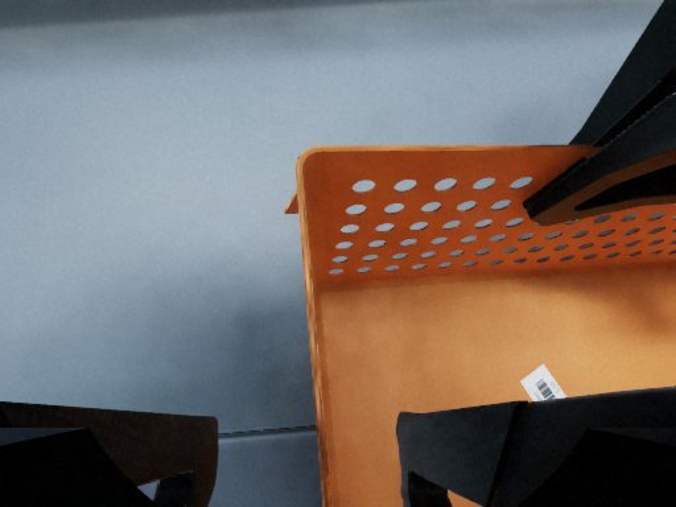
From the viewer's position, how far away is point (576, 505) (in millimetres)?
14

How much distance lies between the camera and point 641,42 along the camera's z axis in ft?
0.383

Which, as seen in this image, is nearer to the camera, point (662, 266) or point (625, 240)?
point (625, 240)

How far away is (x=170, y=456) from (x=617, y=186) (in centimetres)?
16.8

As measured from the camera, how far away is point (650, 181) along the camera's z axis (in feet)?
0.465

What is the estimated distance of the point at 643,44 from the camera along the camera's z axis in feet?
0.380

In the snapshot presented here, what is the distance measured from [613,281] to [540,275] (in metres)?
0.051

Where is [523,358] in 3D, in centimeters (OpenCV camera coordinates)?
(10.6, 6.0, 22.2)

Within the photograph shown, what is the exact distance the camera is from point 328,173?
12.6cm

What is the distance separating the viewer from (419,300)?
225 mm

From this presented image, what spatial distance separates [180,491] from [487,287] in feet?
0.666

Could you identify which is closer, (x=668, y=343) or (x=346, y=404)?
(x=346, y=404)

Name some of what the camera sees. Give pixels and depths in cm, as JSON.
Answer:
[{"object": "orange basket", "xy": [623, 324], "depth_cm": 23.9}]

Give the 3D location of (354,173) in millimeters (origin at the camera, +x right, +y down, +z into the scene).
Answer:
(5, -26, 127)

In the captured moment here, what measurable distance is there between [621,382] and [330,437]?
173 millimetres

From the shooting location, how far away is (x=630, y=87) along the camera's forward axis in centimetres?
11.9

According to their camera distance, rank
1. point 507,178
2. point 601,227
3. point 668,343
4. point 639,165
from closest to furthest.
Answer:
1. point 639,165
2. point 507,178
3. point 601,227
4. point 668,343

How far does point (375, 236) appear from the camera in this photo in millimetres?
171
